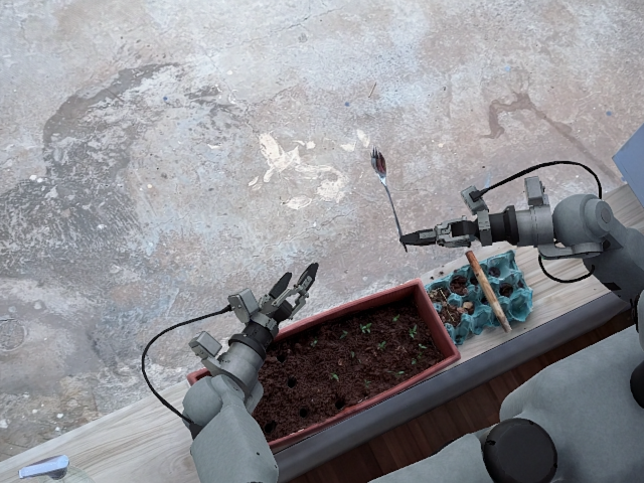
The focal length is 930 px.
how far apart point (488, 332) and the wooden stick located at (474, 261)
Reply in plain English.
About 0.16 metres, straight-line.
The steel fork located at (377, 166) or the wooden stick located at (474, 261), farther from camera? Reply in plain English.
The wooden stick is further away.
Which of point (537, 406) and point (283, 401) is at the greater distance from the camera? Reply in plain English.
It would be point (283, 401).
